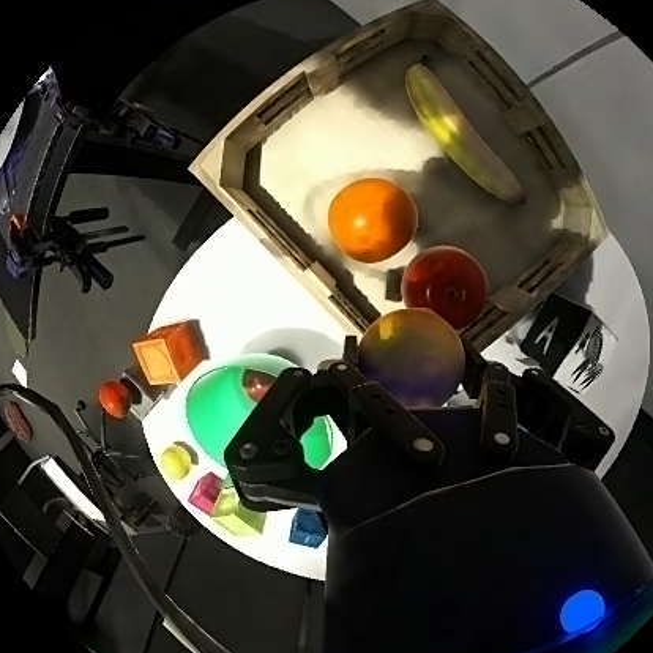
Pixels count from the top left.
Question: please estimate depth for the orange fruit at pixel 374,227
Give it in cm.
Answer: Maybe 18.6 cm.

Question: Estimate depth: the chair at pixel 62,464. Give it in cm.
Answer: I'd estimate 92.5 cm.

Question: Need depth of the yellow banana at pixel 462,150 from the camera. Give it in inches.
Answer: Around 7.4 in.

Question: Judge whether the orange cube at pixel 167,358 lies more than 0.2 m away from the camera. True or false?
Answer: true

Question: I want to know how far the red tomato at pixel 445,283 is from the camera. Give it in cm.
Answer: Approximately 19.5 cm.

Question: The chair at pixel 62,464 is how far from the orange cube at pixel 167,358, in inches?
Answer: Just about 63.5 in.

